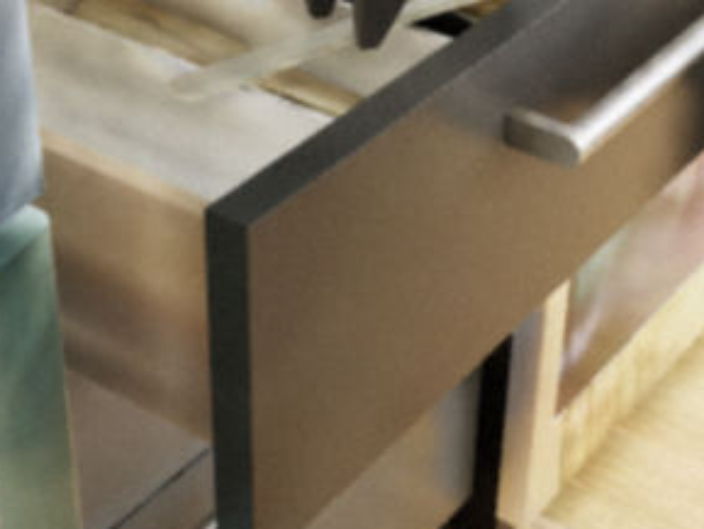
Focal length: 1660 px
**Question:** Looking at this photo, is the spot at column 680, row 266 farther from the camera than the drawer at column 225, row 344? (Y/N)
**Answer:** Y

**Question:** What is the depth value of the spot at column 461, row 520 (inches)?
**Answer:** 63.4 inches

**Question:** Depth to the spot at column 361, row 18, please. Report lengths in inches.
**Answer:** 29.1 inches

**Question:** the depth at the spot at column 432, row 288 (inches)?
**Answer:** 26.3 inches

